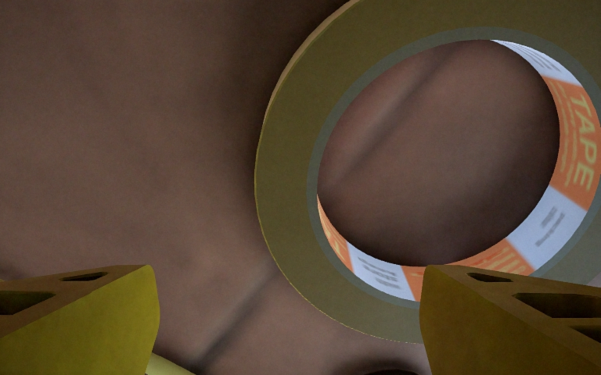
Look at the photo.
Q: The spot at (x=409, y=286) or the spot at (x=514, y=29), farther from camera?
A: The spot at (x=409, y=286).
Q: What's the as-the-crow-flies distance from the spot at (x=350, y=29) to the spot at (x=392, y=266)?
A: 8.0 cm.
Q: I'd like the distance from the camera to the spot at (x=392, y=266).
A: 14.2 cm.
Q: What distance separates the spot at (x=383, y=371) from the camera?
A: 15.8 cm.
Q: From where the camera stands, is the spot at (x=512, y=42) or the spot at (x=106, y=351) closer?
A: The spot at (x=106, y=351).
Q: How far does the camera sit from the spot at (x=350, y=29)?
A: 9.6 cm.
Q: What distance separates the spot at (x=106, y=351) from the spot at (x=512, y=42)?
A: 10.3 cm.
